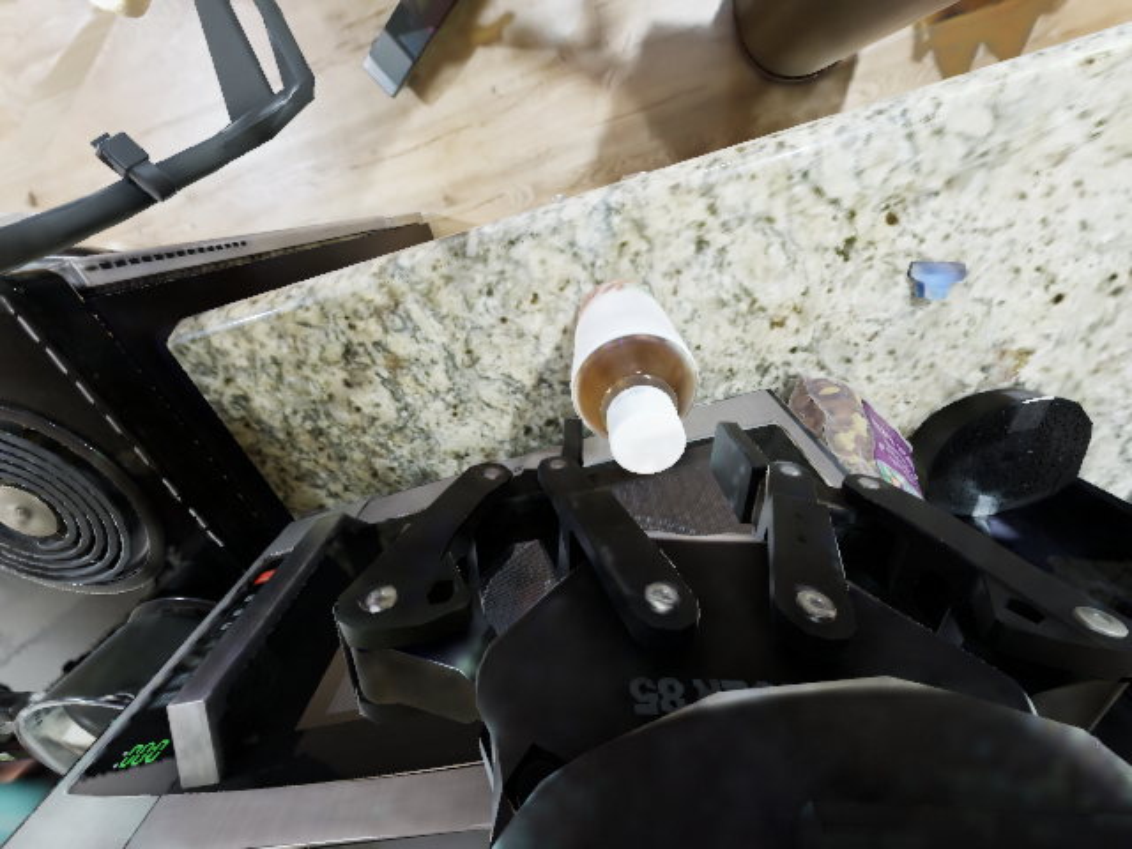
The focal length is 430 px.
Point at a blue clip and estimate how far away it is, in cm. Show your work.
Position in the image: (941, 275)
Edge pixels: (916, 279), (961, 279)
Span in pixels = 961 − 916 = 45 px
True span ≈ 3.2 cm
Distance = focal length × true span / span in pixels = 430 × 3.2 / 45 = 30.6 cm
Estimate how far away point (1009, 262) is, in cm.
32.1
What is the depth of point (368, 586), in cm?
7.8
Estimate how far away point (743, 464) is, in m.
0.135
